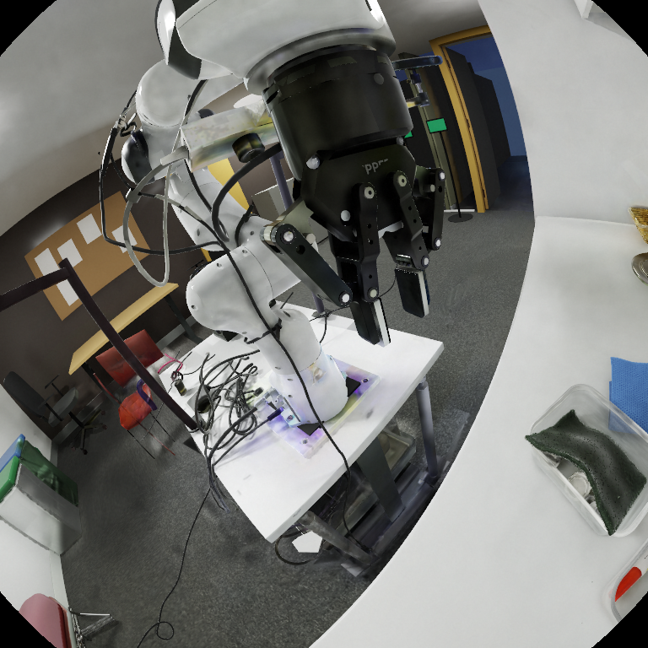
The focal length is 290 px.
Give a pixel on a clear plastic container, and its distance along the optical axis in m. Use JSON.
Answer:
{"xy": [593, 403], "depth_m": 0.226}

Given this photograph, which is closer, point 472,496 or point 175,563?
point 472,496

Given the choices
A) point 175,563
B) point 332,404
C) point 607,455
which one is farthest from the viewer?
point 175,563

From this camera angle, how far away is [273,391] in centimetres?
64.6

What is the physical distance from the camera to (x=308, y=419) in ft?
1.972

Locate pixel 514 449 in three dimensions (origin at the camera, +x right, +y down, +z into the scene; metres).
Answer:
(0.230, 0.151, 0.275)

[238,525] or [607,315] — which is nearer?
[607,315]

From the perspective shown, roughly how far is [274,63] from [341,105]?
0.130 ft

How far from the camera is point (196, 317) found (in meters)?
0.431

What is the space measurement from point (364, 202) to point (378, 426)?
20.22 inches

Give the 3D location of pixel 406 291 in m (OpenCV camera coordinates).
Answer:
(0.060, -0.023, 0.203)

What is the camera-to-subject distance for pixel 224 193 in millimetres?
162

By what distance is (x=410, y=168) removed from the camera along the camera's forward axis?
15.5 centimetres

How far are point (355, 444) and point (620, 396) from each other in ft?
1.547

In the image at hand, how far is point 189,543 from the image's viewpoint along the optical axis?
1.109 meters

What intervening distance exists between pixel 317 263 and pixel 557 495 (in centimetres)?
34.2

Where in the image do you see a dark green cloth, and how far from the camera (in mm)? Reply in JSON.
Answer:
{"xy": [587, 445], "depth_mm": 188}

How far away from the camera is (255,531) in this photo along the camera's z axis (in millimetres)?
1112

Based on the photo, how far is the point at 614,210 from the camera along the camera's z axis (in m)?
0.510
